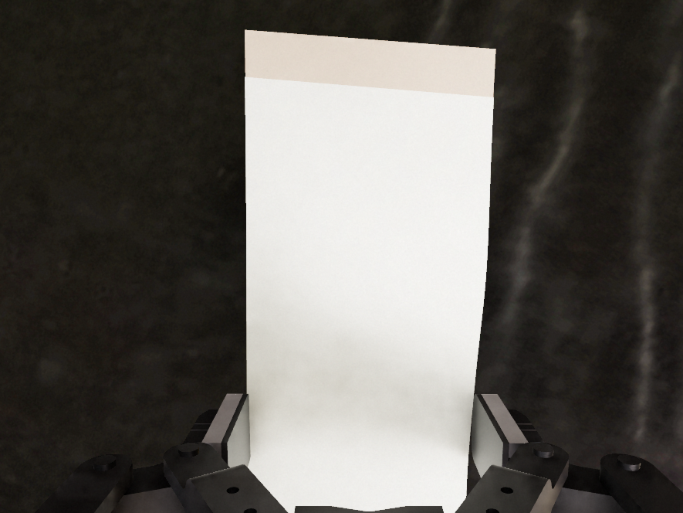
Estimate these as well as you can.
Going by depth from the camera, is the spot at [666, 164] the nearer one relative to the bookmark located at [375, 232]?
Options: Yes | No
No
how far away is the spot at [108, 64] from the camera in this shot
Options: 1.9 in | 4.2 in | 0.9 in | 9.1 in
9.1 in
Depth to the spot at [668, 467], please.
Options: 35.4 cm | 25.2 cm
25.2 cm
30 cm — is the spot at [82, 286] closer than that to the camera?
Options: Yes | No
Yes
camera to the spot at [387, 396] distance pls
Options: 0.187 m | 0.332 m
0.187 m
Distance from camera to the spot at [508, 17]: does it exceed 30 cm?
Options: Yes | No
No
